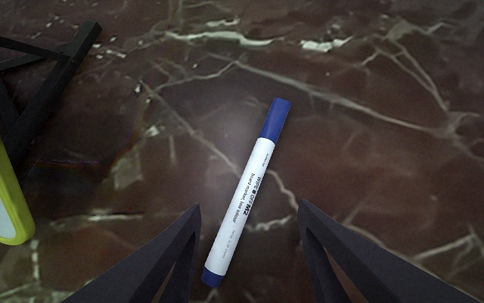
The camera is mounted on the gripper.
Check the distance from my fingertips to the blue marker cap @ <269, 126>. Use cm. around 7.3 centimetres
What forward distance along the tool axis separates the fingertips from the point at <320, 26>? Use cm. around 16.5 centimetres
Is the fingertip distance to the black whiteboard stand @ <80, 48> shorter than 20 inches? yes
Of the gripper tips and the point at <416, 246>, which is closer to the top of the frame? the gripper tips
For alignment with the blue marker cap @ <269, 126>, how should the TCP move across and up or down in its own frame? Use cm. right: 1.9 centimetres; up: 2.8 centimetres
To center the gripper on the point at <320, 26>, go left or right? right
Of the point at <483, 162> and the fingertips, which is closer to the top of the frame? the point at <483, 162>
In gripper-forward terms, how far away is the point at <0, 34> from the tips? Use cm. around 16.6 centimetres
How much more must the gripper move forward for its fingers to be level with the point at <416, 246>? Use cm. around 1.1 centimetres
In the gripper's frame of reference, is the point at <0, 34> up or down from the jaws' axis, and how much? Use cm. up: 9.9 centimetres
